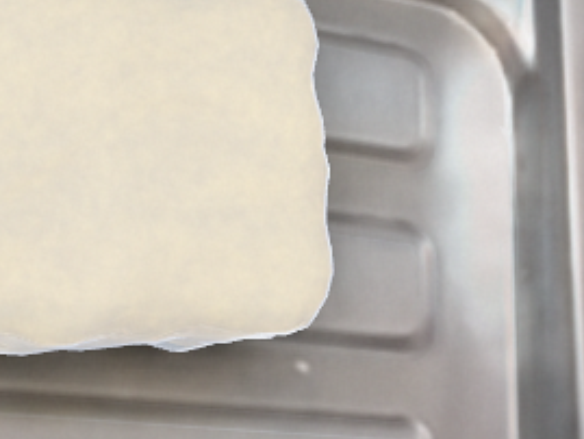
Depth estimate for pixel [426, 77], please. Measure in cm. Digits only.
31.3
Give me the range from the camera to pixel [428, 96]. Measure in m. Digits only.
0.313
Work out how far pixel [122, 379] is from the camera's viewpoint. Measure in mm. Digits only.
270
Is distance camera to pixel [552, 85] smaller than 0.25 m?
no
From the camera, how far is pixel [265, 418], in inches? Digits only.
11.0
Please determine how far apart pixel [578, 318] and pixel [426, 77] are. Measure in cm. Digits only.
6.8
